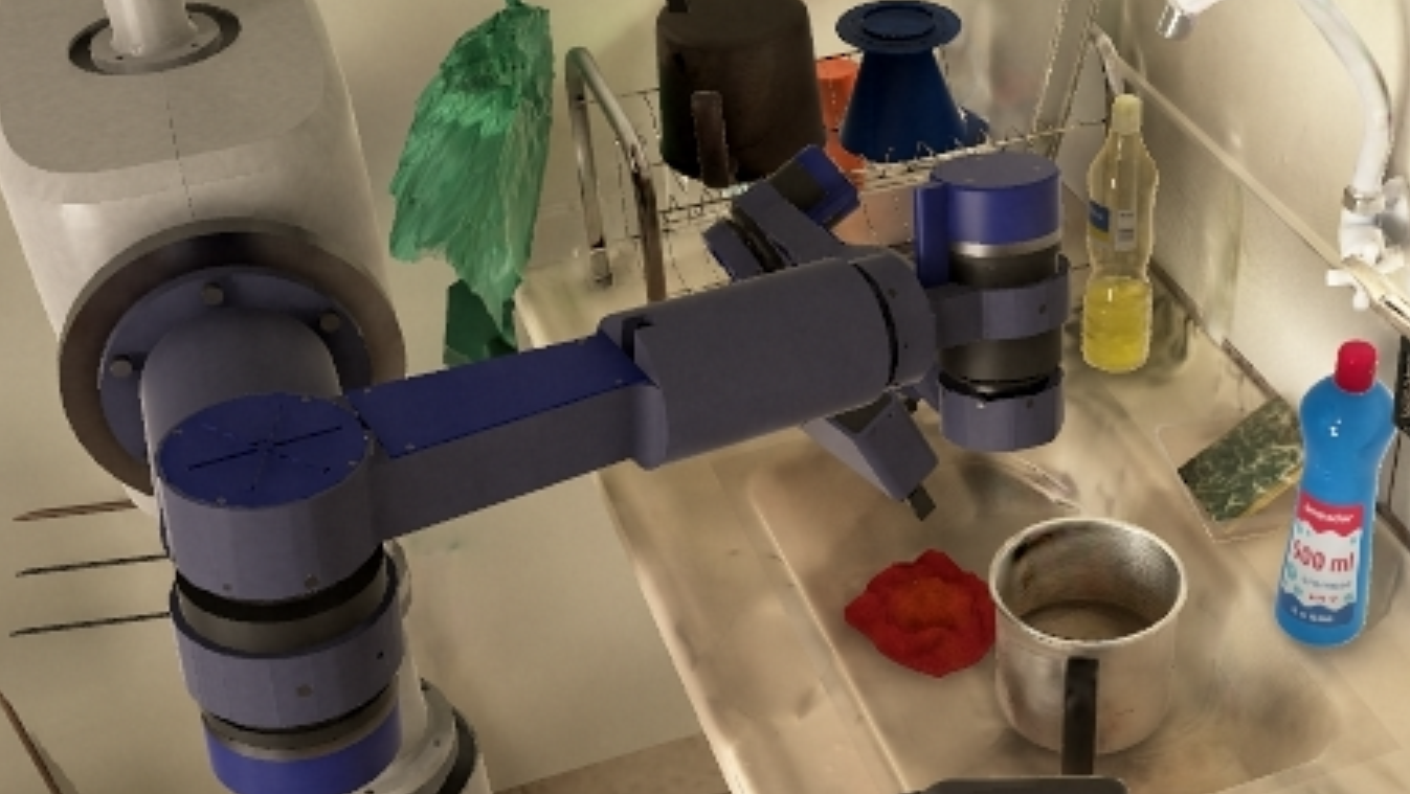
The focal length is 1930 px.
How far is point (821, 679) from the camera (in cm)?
143.8
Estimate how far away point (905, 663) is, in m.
1.59
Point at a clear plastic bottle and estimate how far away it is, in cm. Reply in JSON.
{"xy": [1113, 349], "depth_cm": 171.8}
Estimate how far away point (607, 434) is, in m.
0.85
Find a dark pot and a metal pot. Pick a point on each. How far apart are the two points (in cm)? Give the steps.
Dark pot: pixel (767, 73), depth ≈ 159.6 cm
Metal pot: pixel (1069, 572), depth ≈ 156.8 cm
Offset across the image ≈ 47.9 cm
Depth offset = 159.6 - 156.8 = 2.8 cm
Total distance = √(offset across the image² + depth offset²) = √(47.9² + 2.8²) = 48.0 cm
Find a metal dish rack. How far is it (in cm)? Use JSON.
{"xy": [579, 61], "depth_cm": 165.6}
